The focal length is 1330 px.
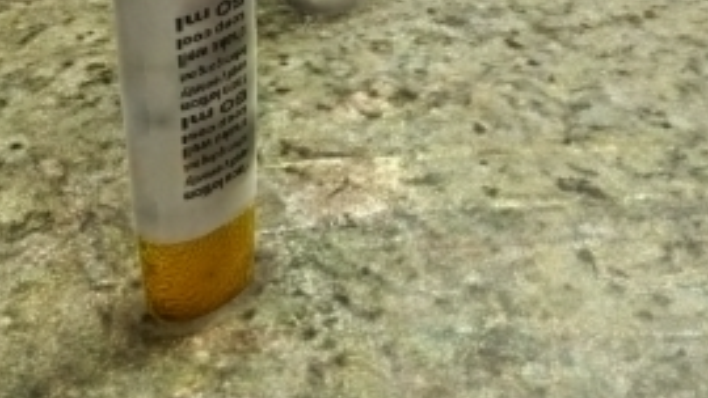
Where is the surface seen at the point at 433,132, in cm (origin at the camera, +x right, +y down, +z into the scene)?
(2.8, -2.4, 47.6)

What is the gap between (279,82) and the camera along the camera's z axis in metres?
0.500

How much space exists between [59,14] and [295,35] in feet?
0.320

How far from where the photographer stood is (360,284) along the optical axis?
16.10 inches

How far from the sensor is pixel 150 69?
0.336 m

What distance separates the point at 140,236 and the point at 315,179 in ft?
0.303

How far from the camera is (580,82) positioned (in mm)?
505

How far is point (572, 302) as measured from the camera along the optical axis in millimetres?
406

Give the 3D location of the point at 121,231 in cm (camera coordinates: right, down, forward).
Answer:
(-7.5, 1.1, 42.6)

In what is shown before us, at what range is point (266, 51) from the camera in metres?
0.518

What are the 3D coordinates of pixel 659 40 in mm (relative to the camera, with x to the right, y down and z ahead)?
(118, -62, 531)

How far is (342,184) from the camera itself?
45.0cm

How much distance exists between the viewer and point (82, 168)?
1.484 feet

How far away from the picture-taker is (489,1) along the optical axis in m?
0.554
